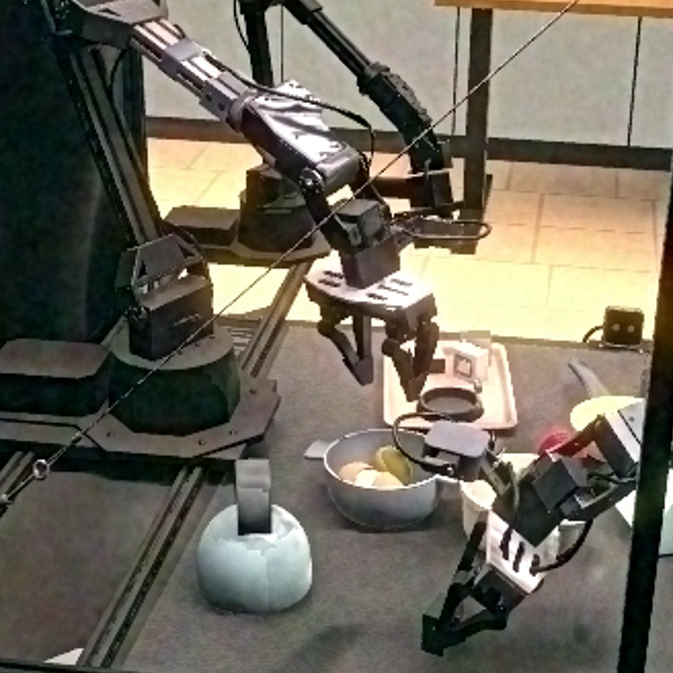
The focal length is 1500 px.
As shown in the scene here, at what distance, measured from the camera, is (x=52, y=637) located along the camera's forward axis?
4.140 feet

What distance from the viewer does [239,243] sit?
203.8 centimetres

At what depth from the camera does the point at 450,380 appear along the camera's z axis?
170.6 cm

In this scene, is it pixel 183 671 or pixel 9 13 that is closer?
pixel 183 671

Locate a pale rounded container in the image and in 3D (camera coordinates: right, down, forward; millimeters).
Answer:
[255, 534], at (-69, 168, 1277)

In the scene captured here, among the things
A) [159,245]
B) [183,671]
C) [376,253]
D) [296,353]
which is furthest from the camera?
[296,353]

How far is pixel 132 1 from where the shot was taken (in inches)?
55.70

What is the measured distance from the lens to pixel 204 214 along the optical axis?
2068 mm

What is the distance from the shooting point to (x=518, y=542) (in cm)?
116.4

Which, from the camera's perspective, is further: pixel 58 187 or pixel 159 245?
pixel 58 187

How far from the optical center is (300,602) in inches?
51.46

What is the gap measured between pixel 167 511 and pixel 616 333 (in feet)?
2.09

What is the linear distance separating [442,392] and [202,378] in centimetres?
29.8

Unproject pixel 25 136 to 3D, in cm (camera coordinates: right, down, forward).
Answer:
(-32.5, -20.9, 158.4)

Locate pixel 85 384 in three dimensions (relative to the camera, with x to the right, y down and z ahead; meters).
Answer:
(-0.255, 0.049, 1.535)

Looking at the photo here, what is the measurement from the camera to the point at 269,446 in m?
1.57

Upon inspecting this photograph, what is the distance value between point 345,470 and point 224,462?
126 millimetres

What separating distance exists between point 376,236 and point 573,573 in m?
0.35
